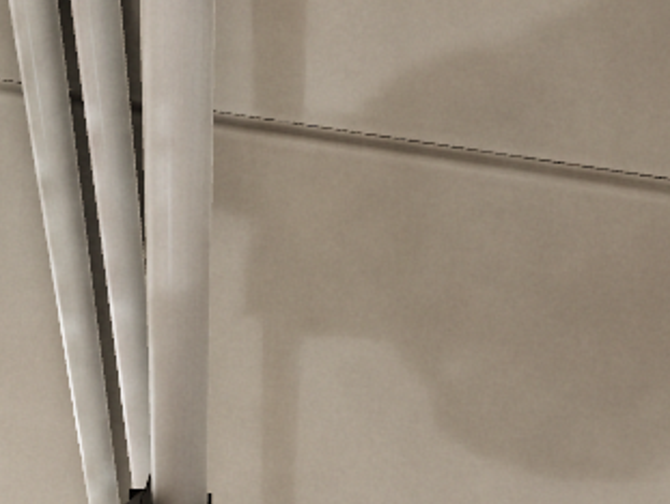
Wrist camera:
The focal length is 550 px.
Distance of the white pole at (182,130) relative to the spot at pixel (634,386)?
The distance from the spot at pixel (634,386) to the white pole at (182,130) is 0.136 meters.

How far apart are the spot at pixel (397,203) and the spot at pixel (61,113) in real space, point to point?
The distance from the spot at pixel (397,203) to the spot at pixel (61,113) is 0.091 meters.

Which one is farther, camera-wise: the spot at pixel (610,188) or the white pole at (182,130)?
Looking at the spot at pixel (610,188) and the white pole at (182,130), the one further back is the spot at pixel (610,188).

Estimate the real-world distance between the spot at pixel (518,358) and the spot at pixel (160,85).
As the crow flies, the spot at pixel (518,358) to the spot at pixel (160,85) is 0.124 meters.

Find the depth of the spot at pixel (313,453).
In camera coordinates, the spot at pixel (313,453) has a depth of 0.197 meters.

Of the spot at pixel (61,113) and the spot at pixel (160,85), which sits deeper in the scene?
Comparing how far the spot at pixel (61,113) and the spot at pixel (160,85) are from the camera, the farther is the spot at pixel (61,113).

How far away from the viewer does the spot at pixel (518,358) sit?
The camera sees the spot at pixel (518,358) at a depth of 0.167 meters.

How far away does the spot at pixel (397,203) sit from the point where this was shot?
The distance from the camera to the spot at pixel (397,203) is 0.146 meters.

